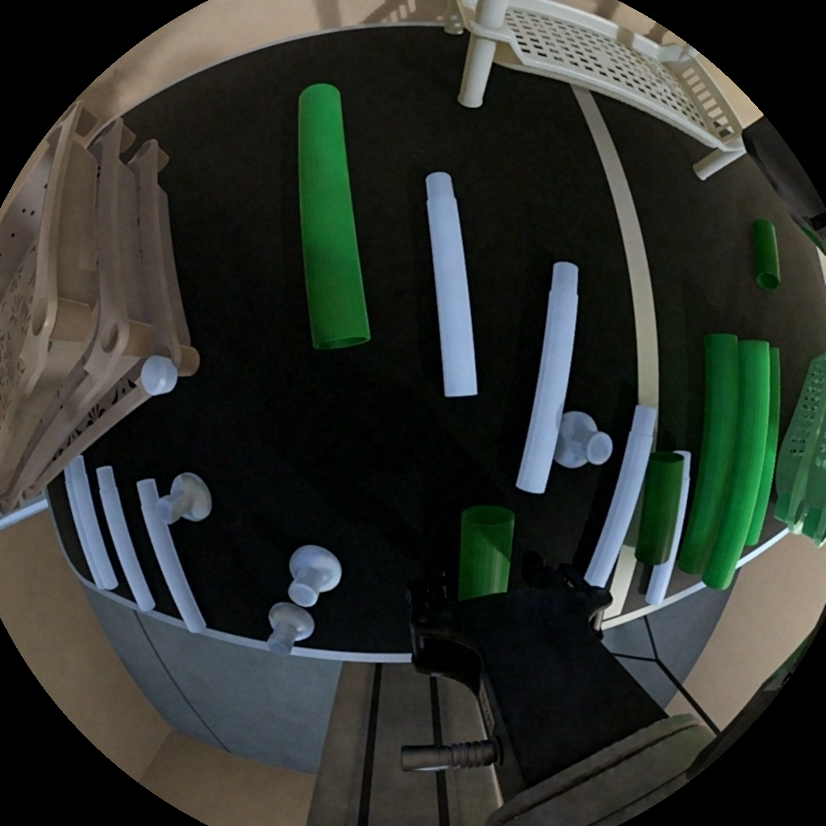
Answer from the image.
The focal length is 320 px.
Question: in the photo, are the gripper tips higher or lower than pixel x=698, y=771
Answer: higher

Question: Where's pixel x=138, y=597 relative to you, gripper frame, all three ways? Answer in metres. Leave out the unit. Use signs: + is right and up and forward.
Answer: [-0.291, -0.070, +0.005]

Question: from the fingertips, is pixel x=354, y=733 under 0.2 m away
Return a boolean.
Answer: false

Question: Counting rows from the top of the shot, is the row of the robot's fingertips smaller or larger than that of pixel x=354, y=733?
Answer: smaller

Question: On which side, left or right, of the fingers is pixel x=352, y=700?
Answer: left

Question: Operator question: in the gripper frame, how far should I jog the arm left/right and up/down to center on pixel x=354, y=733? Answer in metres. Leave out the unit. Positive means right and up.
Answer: [-0.111, -0.276]

